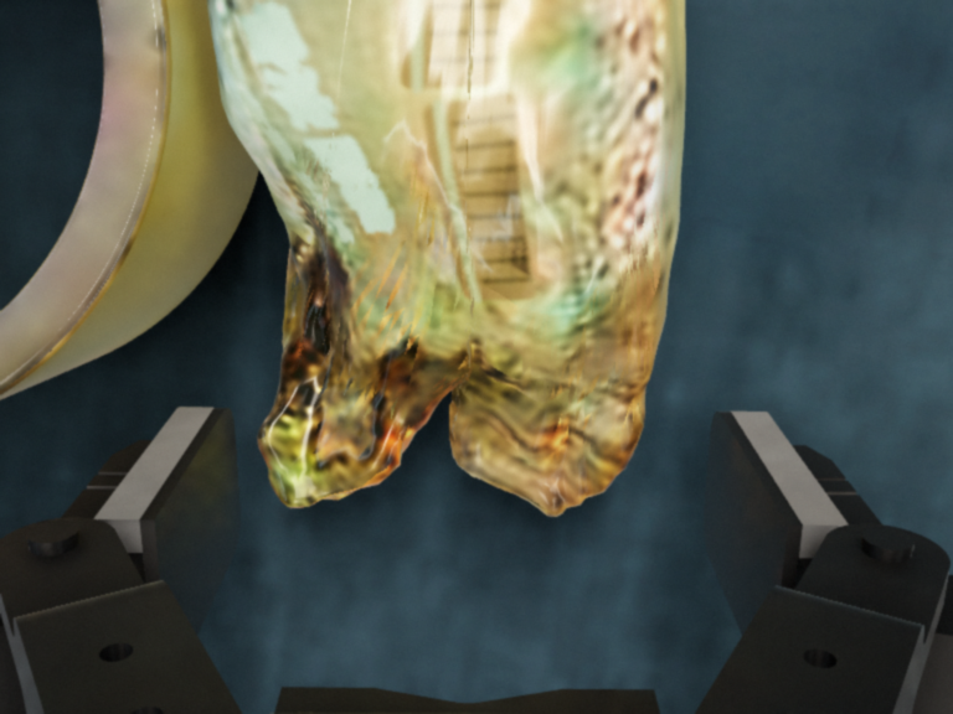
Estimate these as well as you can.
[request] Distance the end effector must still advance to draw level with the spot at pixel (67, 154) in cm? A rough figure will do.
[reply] 3
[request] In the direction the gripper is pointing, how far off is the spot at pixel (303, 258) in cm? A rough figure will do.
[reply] 1
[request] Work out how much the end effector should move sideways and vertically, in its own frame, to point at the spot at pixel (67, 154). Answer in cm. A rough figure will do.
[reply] left by 7; up by 4
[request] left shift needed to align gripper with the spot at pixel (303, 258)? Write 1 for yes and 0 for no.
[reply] 1
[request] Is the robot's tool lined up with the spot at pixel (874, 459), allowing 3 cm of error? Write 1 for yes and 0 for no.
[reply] 0
